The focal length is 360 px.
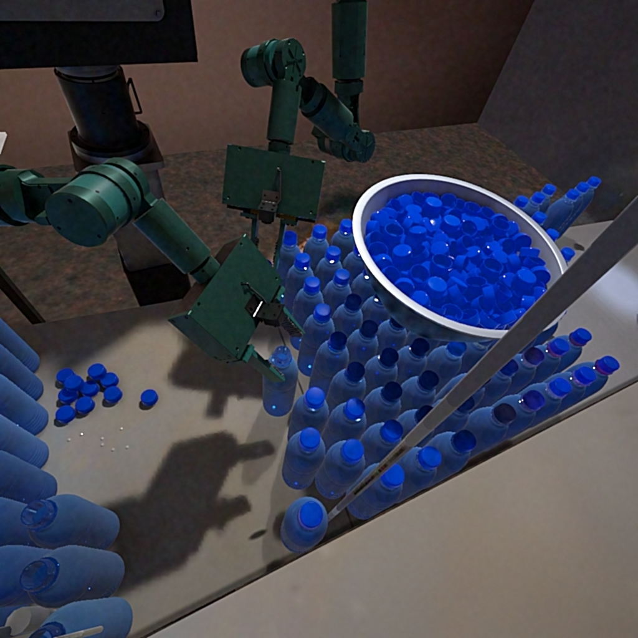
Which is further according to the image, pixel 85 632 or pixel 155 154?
pixel 155 154

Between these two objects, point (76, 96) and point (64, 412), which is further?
point (64, 412)

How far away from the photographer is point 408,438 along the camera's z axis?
23.9 centimetres

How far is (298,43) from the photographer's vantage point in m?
0.524

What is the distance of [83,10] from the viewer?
470mm

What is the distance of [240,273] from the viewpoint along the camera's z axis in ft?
1.536

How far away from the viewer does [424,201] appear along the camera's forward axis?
0.618 m

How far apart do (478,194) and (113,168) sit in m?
0.559

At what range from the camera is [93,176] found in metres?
0.333

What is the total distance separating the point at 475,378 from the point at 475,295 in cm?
40.1

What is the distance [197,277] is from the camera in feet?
1.440

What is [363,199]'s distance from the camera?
555 mm

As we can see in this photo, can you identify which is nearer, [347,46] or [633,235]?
[633,235]

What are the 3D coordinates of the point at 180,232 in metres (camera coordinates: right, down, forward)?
(-0.158, -0.099, 0.407)

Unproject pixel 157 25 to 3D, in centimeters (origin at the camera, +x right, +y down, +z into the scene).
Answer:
(-23.3, -42.5, 51.8)

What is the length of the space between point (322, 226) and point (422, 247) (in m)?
0.246

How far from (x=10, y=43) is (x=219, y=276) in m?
0.417
